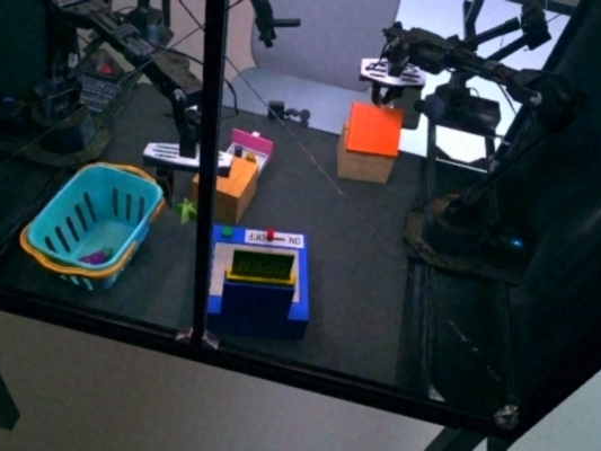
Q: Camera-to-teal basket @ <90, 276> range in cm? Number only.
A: 94.8
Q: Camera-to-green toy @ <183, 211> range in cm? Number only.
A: 99.7
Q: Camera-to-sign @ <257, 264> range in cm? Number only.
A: 91.8
